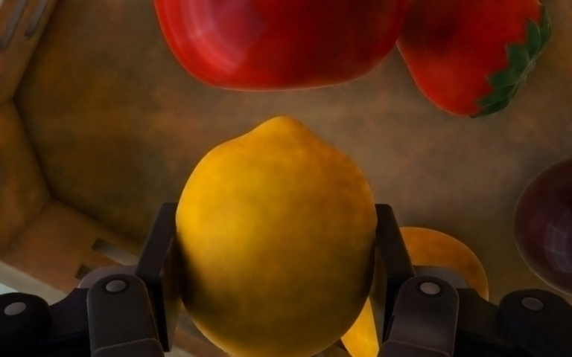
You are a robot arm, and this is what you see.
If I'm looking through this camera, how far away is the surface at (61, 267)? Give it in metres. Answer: The surface at (61, 267) sits about 0.211 metres away.
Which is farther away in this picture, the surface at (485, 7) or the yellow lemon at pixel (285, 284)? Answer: the surface at (485, 7)
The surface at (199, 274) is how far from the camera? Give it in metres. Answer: The surface at (199, 274) sits about 0.135 metres away.
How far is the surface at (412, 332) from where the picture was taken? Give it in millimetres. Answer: I'd estimate 107 millimetres.
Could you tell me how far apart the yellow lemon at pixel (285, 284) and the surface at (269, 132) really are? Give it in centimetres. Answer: My estimate is 3.8 centimetres.
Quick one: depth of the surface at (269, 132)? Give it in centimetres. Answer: Estimated at 14.3 centimetres.
